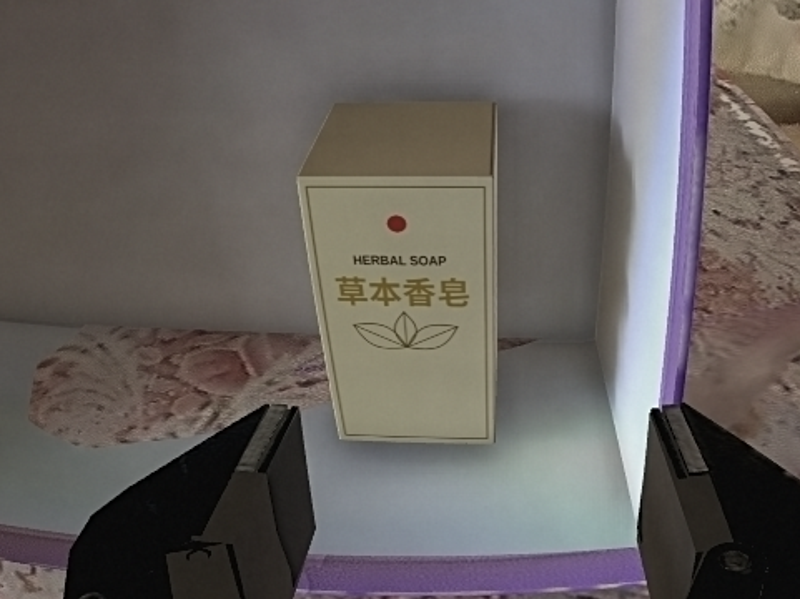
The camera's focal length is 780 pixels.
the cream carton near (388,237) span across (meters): 0.051
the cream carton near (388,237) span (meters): 0.108
